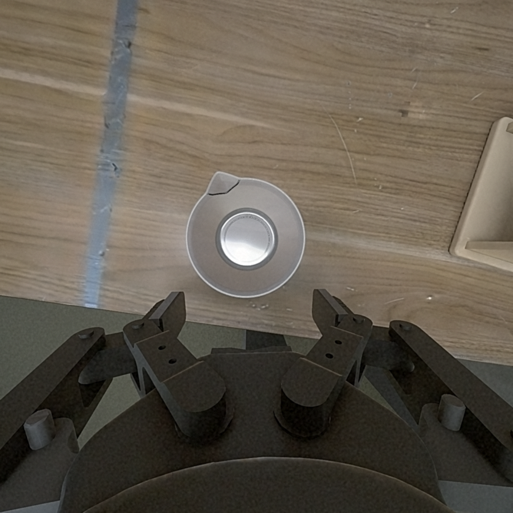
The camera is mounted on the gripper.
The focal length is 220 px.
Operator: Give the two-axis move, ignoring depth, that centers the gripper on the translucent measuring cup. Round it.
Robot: right: 0 cm, then up: 3 cm
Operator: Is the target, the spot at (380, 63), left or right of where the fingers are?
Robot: right
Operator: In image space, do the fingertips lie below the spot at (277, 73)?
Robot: yes
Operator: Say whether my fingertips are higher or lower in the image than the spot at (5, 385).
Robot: higher
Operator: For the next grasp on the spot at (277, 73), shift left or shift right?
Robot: right
